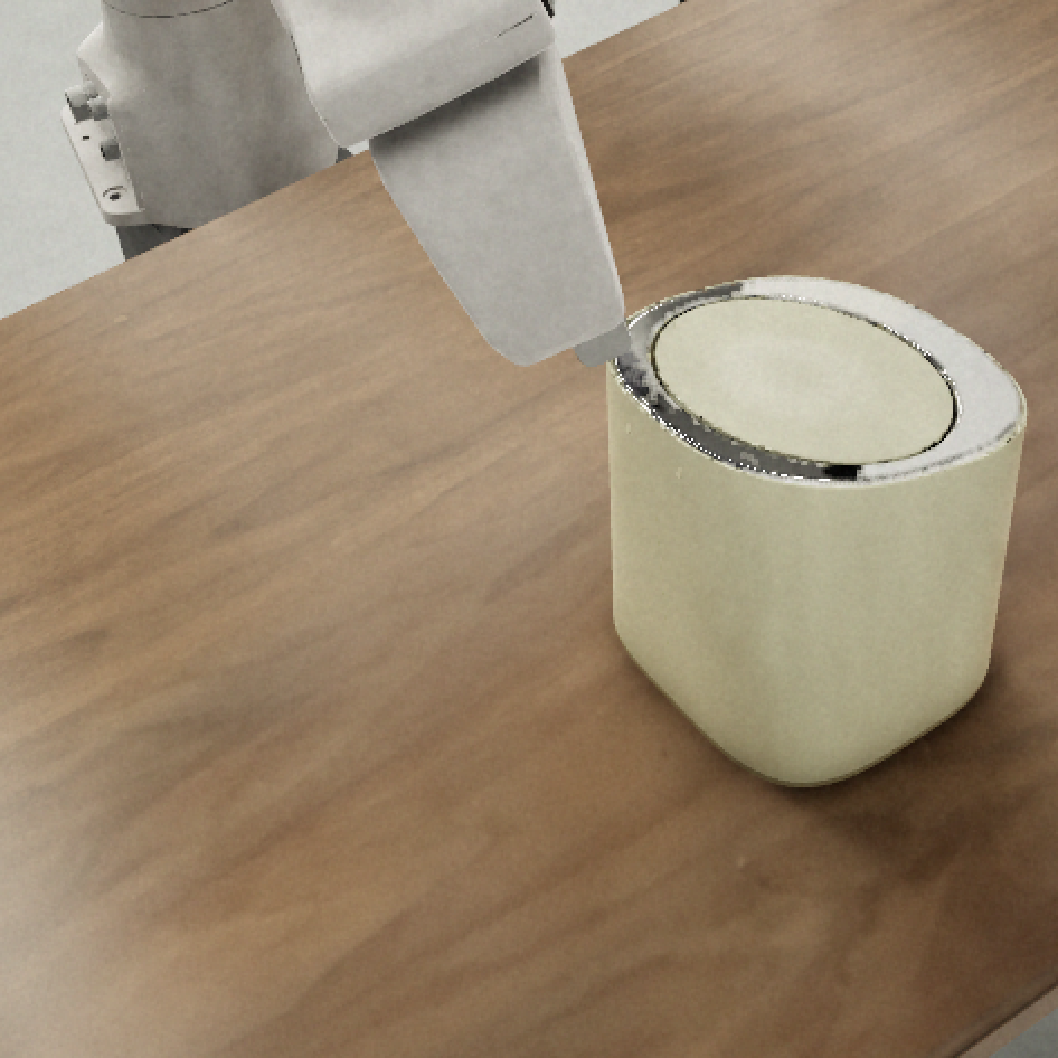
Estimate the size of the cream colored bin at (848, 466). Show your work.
Real size ≈ 18.9 cm
Opposite edges: (816, 277), (816, 786)
Apparent size = 786 - 277 = 509 px
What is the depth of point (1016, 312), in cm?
78.2
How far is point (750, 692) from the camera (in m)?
0.590
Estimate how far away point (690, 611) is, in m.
0.587
